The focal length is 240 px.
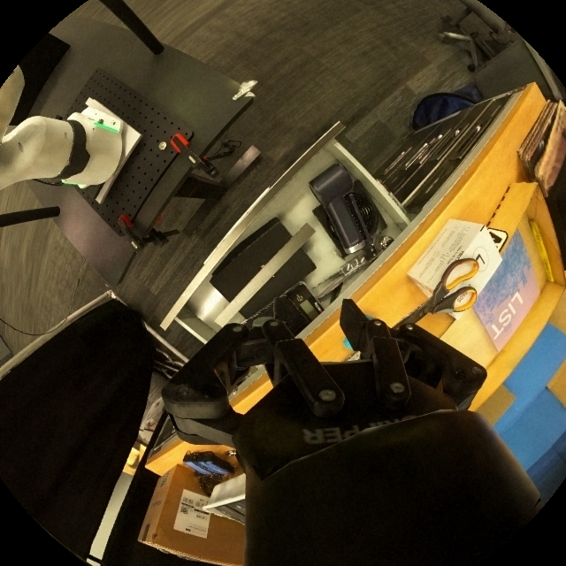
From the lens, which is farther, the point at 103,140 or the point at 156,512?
the point at 156,512

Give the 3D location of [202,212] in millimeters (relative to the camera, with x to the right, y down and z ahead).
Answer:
(-440, -382, 1198)

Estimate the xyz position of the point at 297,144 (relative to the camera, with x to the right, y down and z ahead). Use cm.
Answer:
(8.0, -75.5, 113.9)

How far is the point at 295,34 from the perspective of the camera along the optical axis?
2.888 feet

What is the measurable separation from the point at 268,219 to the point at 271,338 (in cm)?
41.7

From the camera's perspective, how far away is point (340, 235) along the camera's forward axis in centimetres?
45.8

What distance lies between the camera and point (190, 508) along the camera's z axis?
44.8 centimetres

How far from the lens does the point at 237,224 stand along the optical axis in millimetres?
433

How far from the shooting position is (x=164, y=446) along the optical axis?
2.043 ft

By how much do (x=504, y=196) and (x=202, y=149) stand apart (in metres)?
0.65

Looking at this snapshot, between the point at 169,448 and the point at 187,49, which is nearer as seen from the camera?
the point at 169,448

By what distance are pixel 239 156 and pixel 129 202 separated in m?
0.88

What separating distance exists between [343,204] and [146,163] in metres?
0.44

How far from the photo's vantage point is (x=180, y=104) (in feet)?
1.30

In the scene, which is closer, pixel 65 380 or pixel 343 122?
pixel 65 380

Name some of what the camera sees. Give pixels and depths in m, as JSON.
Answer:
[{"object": "white printed box", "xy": [478, 240], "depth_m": 0.260}]

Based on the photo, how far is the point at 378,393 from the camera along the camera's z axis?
2.84 inches

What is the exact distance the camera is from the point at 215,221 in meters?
1.27
